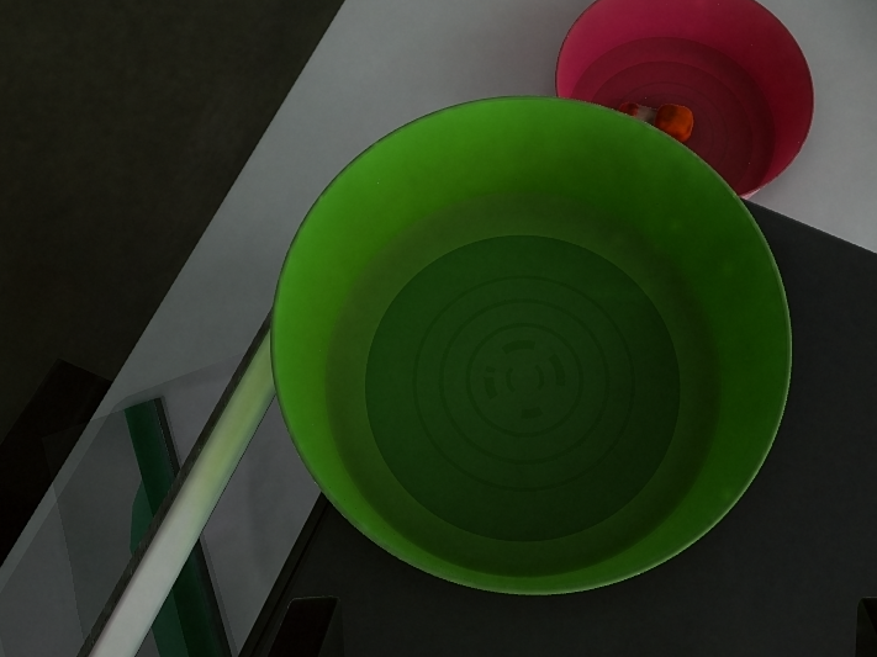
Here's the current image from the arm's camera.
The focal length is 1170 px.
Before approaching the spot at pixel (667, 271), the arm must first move 22 mm right and 12 mm up.
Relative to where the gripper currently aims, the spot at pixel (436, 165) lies 39 mm left and 45 mm up.
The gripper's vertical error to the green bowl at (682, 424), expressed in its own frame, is 23 mm down.
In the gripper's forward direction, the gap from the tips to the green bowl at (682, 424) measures 120 mm.
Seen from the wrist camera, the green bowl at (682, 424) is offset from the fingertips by 25 mm right.
